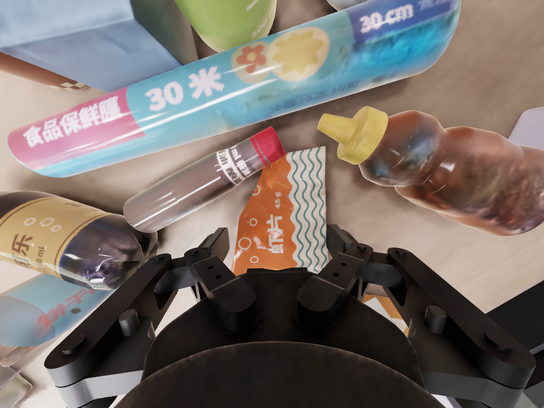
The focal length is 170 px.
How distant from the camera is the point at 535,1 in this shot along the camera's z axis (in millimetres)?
121

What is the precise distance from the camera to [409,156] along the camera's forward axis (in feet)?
0.339

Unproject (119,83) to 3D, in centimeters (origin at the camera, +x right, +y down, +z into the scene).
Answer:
(-10.5, -8.3, 11.7)

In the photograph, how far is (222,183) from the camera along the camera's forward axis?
13.0 cm

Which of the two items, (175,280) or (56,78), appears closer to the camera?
(175,280)

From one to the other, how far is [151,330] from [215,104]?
11.9 cm

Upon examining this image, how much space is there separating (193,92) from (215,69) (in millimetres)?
19

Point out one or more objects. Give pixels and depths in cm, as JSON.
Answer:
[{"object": "blue cylinder", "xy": [235, 76], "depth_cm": 9.8}]

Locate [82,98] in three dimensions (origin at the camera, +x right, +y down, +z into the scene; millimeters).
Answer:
(-162, -91, 145)

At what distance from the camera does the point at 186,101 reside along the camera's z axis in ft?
0.339

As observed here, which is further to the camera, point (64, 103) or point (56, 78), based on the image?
point (64, 103)

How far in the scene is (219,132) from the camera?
0.409 feet

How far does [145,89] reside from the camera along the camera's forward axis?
4.08 inches

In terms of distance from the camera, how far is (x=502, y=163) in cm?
10.2

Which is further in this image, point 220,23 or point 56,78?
point 56,78

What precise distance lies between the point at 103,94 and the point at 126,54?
0.085 m

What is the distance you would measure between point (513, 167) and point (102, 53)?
0.241 meters

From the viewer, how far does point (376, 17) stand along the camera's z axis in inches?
3.55
